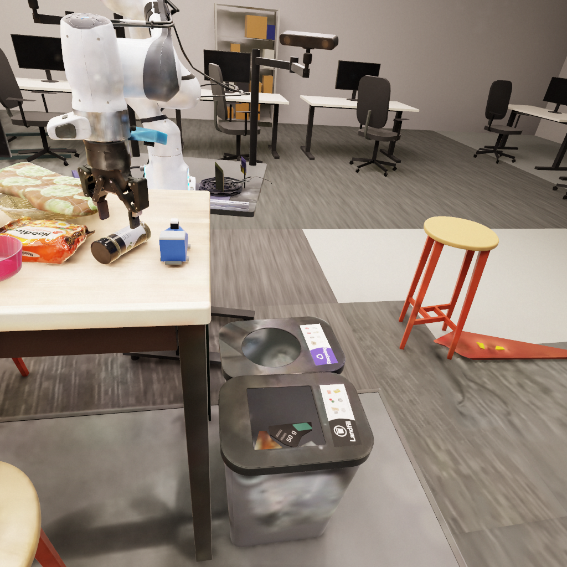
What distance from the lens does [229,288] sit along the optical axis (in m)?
2.524

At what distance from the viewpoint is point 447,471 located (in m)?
1.534

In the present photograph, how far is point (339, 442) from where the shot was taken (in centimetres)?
99.2

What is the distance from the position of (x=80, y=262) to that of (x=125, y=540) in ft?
3.298

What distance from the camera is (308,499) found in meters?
1.088

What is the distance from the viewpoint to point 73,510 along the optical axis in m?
1.310

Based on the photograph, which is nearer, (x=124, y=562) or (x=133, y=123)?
(x=124, y=562)

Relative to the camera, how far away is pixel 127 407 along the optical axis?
5.501ft

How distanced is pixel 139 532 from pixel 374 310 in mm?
1694

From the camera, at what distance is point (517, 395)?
1.915m

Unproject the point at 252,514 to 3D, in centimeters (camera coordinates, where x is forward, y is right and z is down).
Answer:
(109.6, -8.8, 65.8)

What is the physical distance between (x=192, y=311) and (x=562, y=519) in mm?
1614

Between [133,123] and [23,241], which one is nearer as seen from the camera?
[23,241]

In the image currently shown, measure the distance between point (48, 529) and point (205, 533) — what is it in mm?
562

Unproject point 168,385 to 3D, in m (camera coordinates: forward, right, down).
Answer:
(1.795, -0.537, 0.477)

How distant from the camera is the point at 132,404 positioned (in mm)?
1691

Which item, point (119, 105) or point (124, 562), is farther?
point (124, 562)
